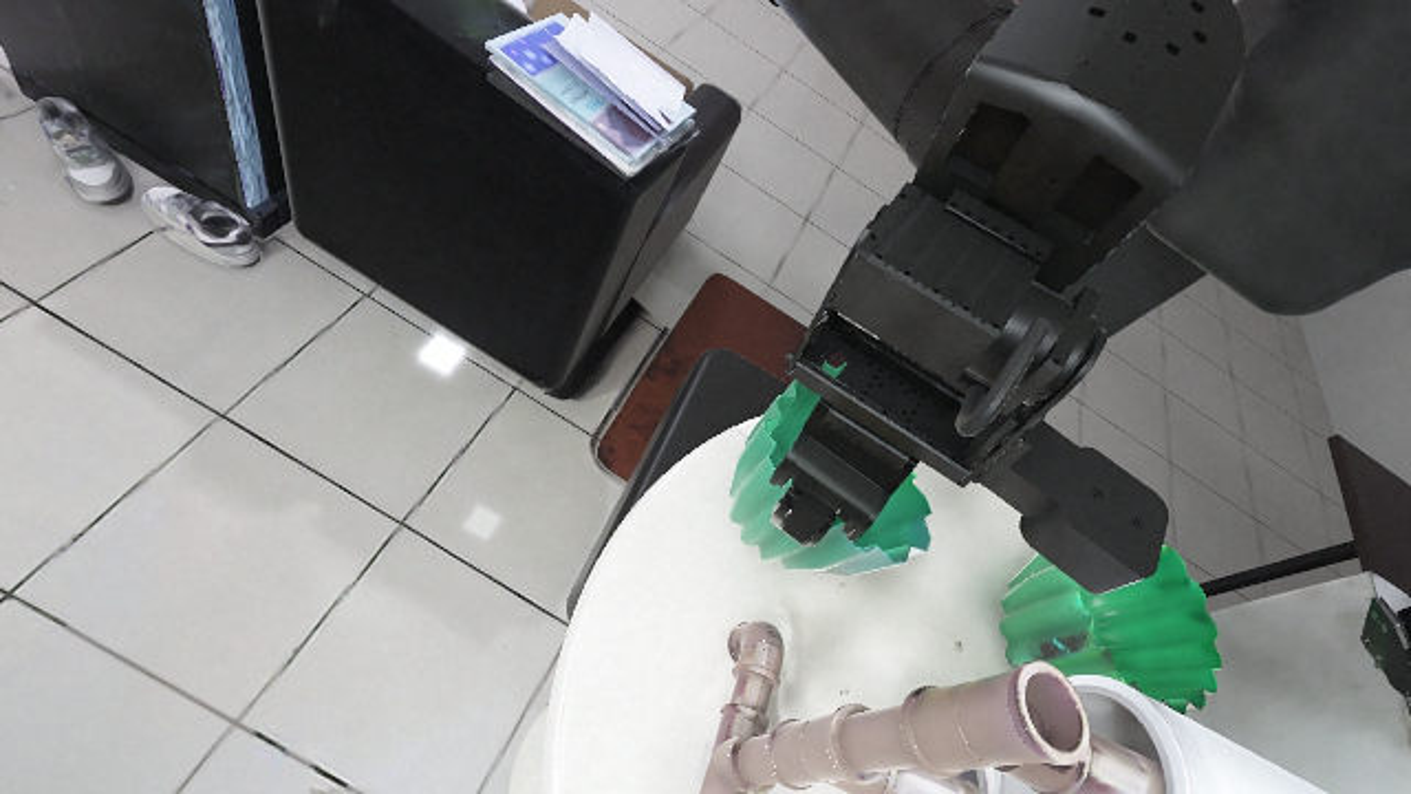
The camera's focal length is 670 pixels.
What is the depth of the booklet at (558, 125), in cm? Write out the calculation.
Physical size ≈ 26.4 cm
Edge pixels: (488, 72), (629, 178)
Size in pixels = √((629 - 488)² + (178 - 72)²) = 176 px
Depth = focal length · physical size / size in pixels = 670 · 26.4 / 176 = 100.5 cm
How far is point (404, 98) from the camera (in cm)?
110.1
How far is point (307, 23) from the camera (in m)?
1.079
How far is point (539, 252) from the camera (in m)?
1.222
